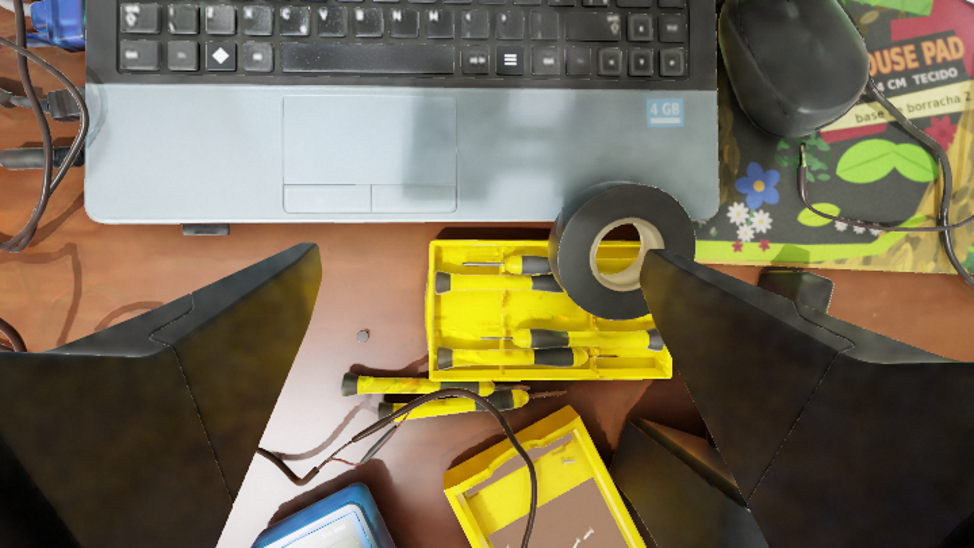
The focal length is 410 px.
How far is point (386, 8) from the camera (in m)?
0.22
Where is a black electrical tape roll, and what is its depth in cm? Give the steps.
Pixel: (647, 207)
Endpoints: (572, 301), (663, 190)
Size in the image = sqrt((663 - 572)^2 + (301 - 190)^2) = 144 px
Real size ≈ 7.1 cm
Depth = focal length * real size / size in the image = 410 * 7.1 / 144 = 20.2 cm
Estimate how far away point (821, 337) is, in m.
0.07
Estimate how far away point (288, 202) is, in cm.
21.8
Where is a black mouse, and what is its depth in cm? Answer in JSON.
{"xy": [809, 62], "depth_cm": 22.5}
